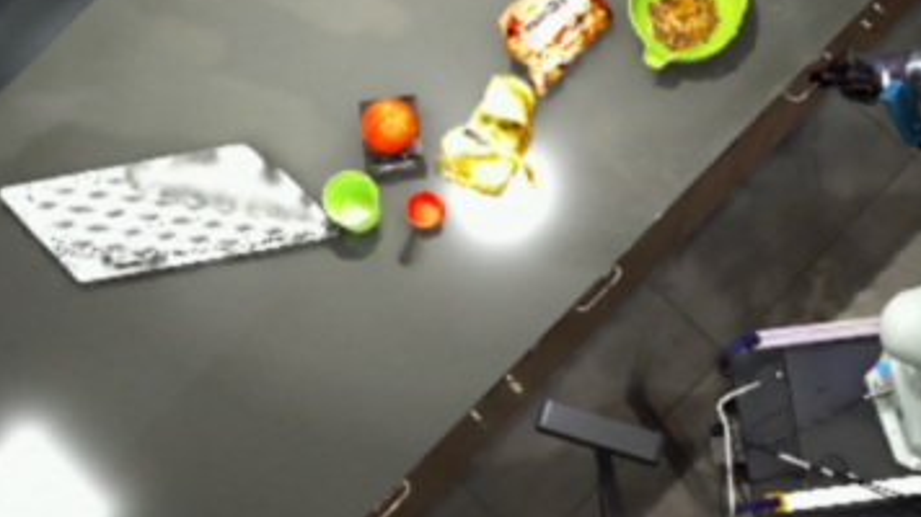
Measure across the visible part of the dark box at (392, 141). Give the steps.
True span ≈ 12.8 cm
Edge pixels: (388, 98), (396, 173)
Apparent span = √((396 − 388)² + (173 − 98)²) = 75 px
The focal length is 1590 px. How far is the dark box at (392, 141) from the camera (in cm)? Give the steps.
Depth = focal length × true span ÷ apparent span = 1590 × 12.8 ÷ 75 = 271.4 cm
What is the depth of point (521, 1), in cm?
257.4
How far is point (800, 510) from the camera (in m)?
2.54
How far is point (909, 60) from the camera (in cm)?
255.8
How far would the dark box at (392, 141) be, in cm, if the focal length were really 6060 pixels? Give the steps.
Depth = focal length × true span ÷ apparent span = 6060 × 12.8 ÷ 75 = 1034.2 cm
